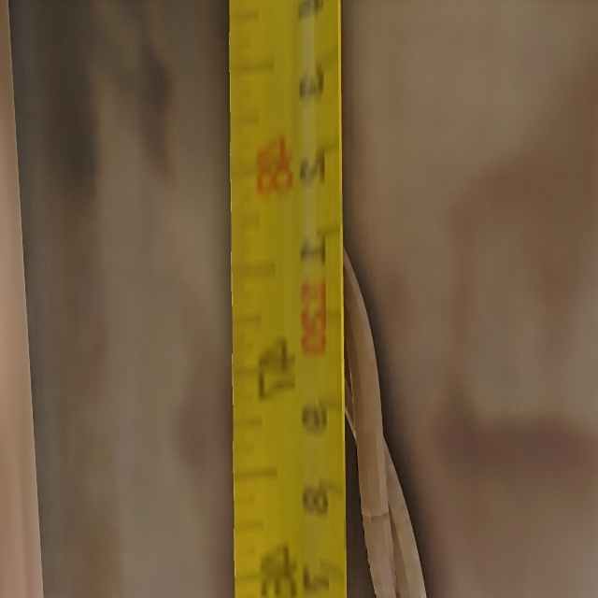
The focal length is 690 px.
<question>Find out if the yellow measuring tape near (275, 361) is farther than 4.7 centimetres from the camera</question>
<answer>yes</answer>
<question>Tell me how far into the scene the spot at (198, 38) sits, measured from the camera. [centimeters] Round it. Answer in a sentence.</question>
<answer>The camera sees the spot at (198, 38) at a depth of 11 centimetres.</answer>
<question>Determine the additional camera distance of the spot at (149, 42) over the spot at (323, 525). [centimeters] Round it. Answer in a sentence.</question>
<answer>Seen from the camera, the spot at (149, 42) lies further off than the spot at (323, 525) by about 3 centimetres.</answer>
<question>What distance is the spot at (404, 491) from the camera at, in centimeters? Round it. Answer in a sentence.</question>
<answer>The z-distance from the camera to the spot at (404, 491) is 10 centimetres.</answer>
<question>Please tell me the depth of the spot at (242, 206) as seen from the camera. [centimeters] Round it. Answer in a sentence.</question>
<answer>Along the camera's viewing axis, the spot at (242, 206) is 9 centimetres out.</answer>
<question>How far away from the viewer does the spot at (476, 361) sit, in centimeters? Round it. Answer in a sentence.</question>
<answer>The photo places the spot at (476, 361) at a depth of 10 centimetres.</answer>
